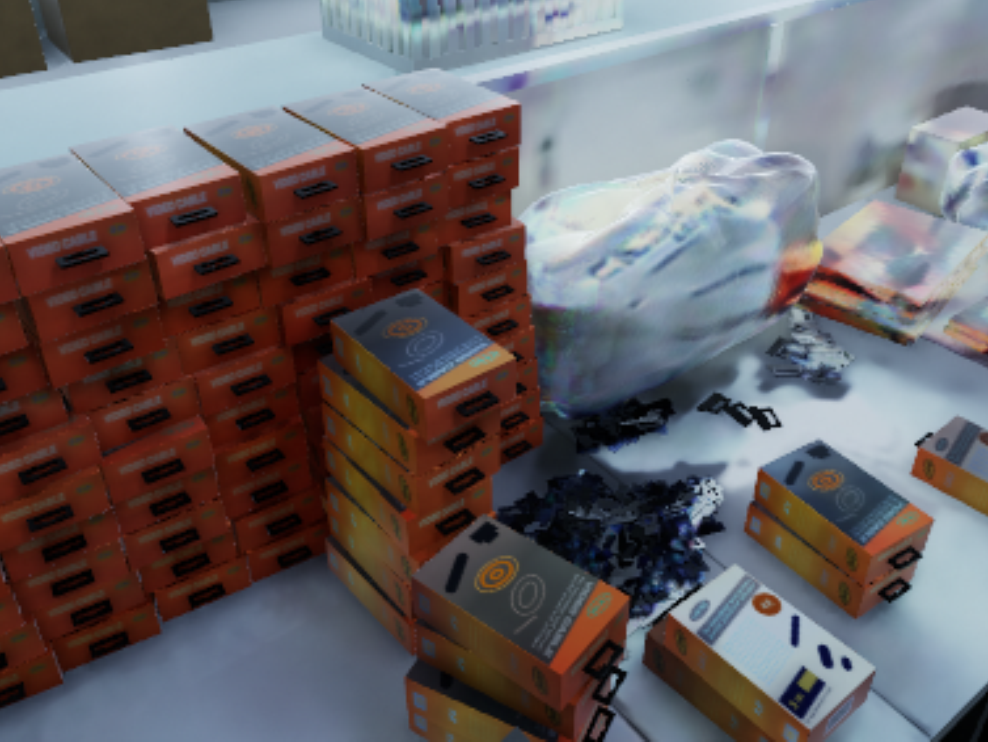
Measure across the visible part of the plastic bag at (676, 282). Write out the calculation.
Real size ~ 28.8 cm
Edge pixels: (643, 173), (701, 364)
Size in pixels = sqrt((701 - 643)**2 + (364 - 173)**2) = 200 px
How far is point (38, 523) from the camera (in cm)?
82.4
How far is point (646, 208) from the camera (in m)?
1.175
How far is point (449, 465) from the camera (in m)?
0.849
